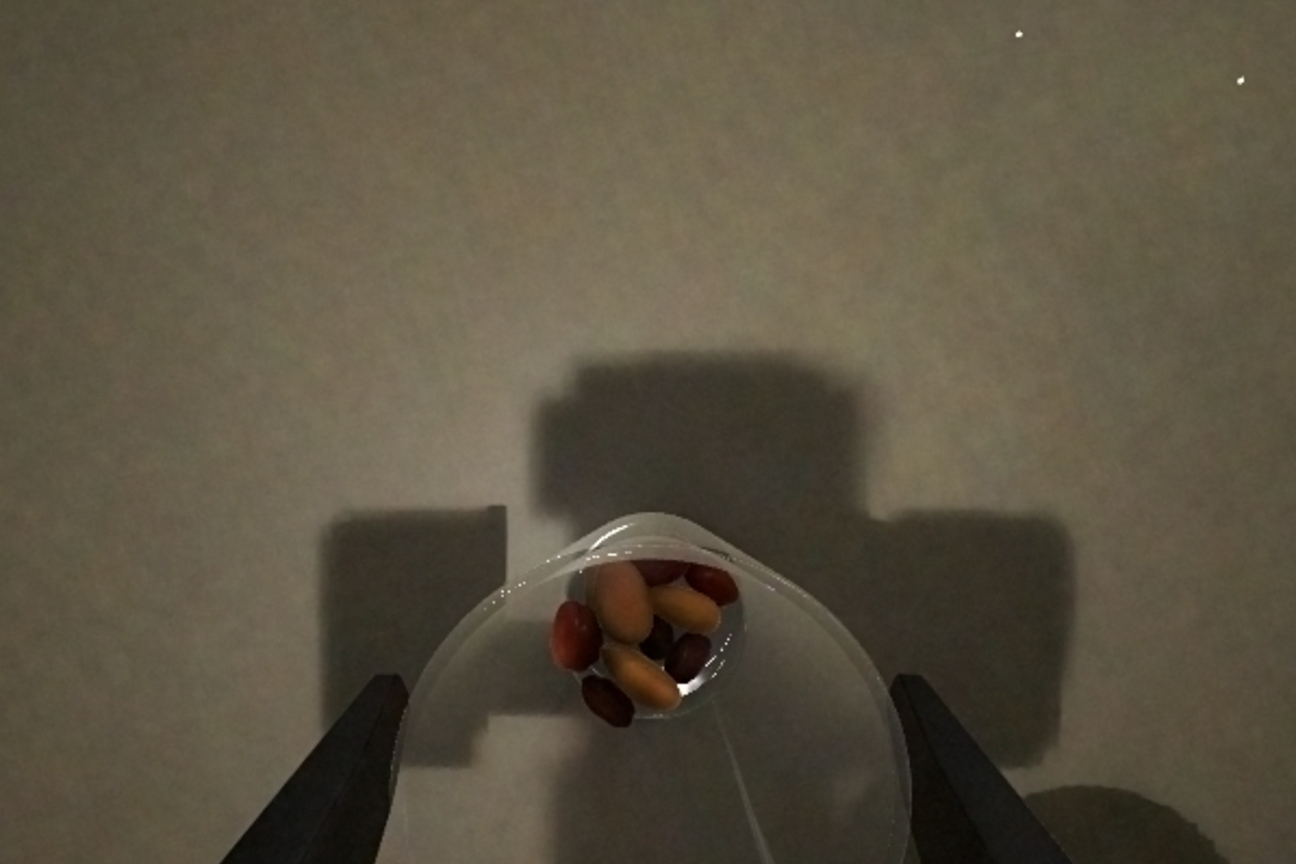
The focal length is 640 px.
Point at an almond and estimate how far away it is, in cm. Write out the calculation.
Location: (626, 669)
Edges: (607, 644), (672, 709)
Size in the image = sqrt((672 - 607)**2 + (709 - 644)**2) = 92 px
Real size ~ 2.3 cm
Distance = focal length * real size / size in the image = 640 * 2.3 / 92 = 16.0 cm
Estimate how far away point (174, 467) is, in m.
0.17
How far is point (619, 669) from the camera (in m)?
0.15
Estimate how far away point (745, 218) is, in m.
0.17
